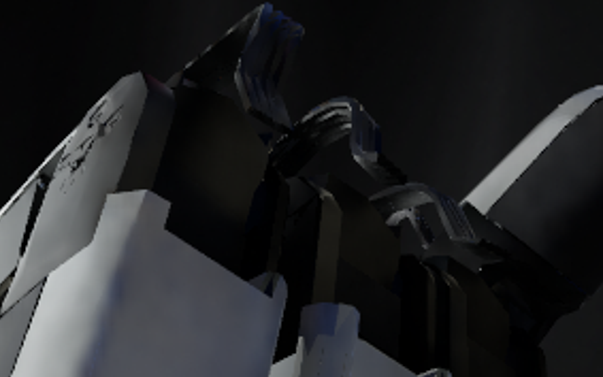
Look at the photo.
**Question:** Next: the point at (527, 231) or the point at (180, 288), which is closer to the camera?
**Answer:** point at (180, 288)

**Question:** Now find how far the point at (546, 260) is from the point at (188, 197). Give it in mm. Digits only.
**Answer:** 69

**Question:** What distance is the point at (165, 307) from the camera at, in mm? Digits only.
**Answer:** 63

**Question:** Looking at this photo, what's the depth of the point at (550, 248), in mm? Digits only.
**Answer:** 128

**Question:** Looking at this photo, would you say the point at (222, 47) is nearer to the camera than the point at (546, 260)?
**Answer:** Yep

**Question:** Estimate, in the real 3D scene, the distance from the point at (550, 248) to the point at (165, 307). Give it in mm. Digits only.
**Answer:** 77

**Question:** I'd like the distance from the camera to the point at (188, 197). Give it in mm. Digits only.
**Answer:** 78

